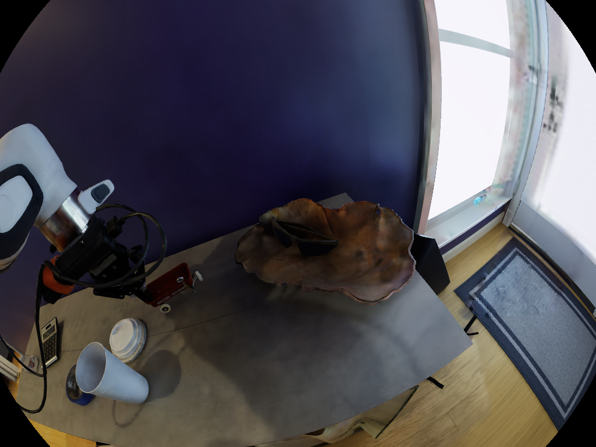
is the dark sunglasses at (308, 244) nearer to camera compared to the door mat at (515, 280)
Yes.
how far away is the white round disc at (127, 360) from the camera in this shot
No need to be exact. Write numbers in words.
Twenty-nine centimetres.
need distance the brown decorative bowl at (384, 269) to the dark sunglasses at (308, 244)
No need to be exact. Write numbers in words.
Fourteen centimetres.
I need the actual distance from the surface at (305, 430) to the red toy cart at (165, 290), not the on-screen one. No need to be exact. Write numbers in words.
Thirty-two centimetres.
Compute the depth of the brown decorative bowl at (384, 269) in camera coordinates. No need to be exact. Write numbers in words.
Thirty-five centimetres.
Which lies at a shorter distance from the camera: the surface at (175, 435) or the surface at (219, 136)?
The surface at (175, 435).
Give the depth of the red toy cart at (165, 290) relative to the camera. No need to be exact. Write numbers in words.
Thirty-six centimetres.
